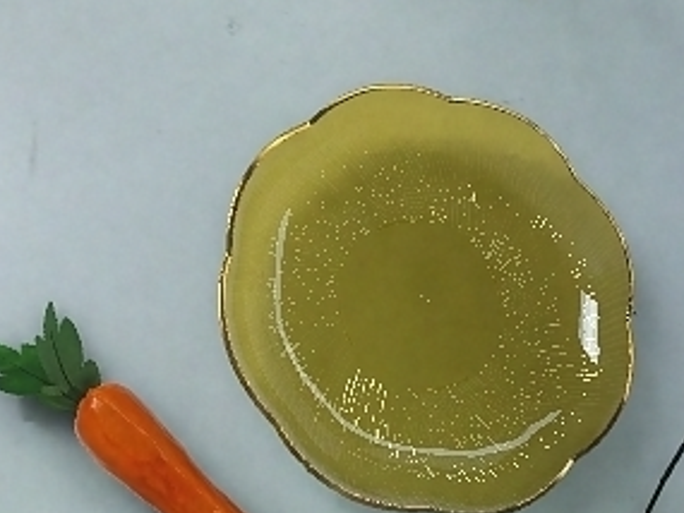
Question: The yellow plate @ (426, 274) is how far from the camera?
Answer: About 44.6cm.

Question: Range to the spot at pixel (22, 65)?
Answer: I'd estimate 43.5cm.

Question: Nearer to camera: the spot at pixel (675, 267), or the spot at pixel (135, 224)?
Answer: The closer one is the spot at pixel (135, 224).

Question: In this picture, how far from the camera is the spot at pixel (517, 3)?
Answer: The camera is 53.3cm from the spot at pixel (517, 3).

